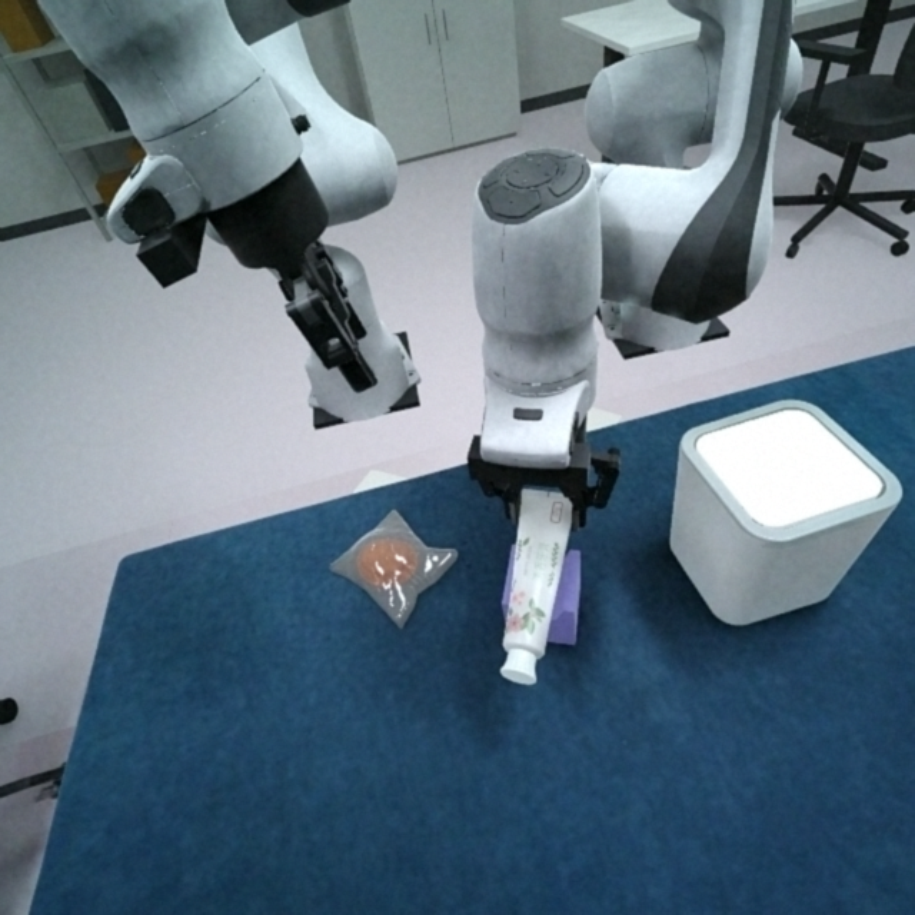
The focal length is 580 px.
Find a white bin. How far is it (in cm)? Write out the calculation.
Pixel: (749, 478)
Endpoints: (694, 584), (836, 424)
Size in pixels = √((836 − 694)² + (584 − 424)²) = 214 px
True size ≈ 20.7 cm
Depth = focal length × true size / size in pixels = 580 × 20.7 / 214 = 56.1 cm
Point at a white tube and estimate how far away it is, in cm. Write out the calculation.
Pixel: (531, 619)
Endpoints: (513, 571), (560, 577)
Size in pixels = √((560 − 513)² + (577 − 571)²) = 47 px
True size ≈ 4.4 cm
Depth = focal length × true size / size in pixels = 580 × 4.4 / 47 = 54.3 cm
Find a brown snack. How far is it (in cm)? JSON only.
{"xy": [379, 569], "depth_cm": 67.4}
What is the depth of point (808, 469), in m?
0.512
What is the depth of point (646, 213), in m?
0.387
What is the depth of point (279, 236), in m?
0.382
